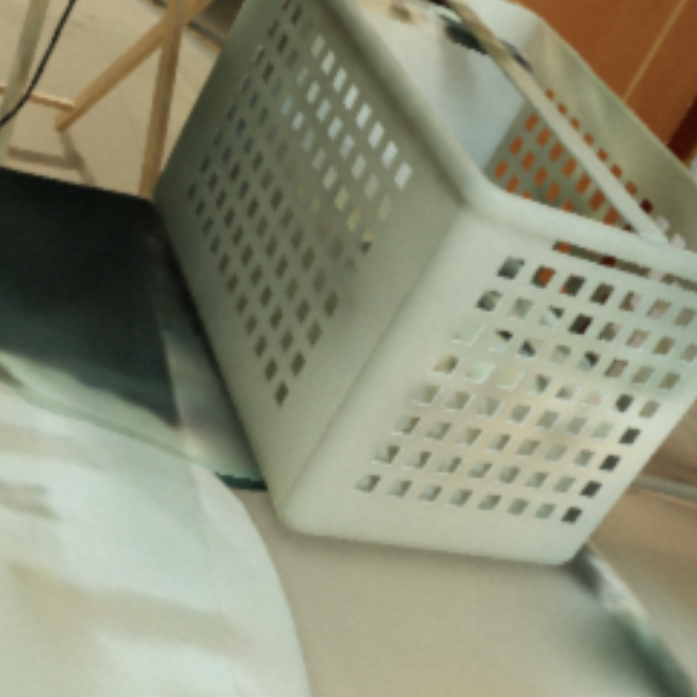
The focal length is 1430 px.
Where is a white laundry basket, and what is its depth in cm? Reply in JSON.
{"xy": [396, 349], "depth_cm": 89.2}
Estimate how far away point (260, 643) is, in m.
0.817
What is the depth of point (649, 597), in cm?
111.1
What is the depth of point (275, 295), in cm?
102.2
